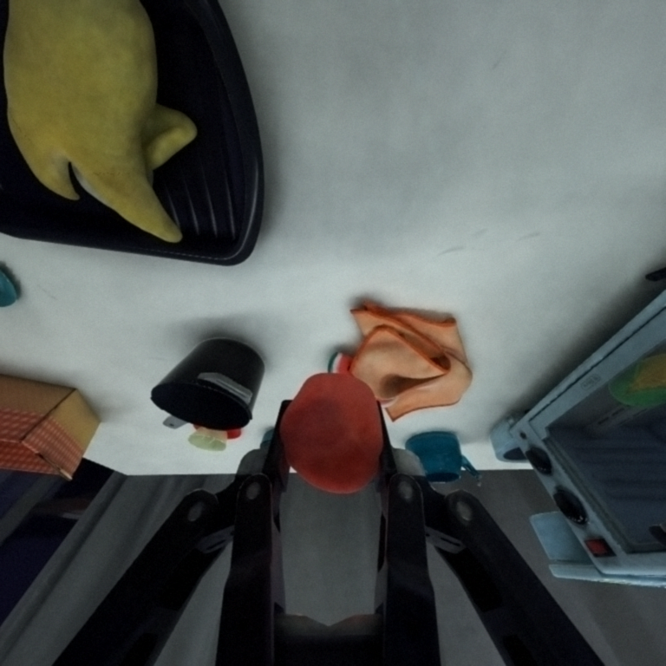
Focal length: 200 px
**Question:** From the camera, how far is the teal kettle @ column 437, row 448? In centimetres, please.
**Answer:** 42.1

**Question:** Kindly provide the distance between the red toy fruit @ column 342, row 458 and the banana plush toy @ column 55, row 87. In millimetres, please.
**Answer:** 217

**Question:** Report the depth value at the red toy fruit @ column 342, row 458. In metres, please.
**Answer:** 0.076

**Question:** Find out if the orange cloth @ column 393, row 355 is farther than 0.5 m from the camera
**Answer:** No.

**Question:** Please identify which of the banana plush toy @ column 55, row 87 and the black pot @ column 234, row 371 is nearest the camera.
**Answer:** banana plush toy

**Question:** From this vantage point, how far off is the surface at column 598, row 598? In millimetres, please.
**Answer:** 555

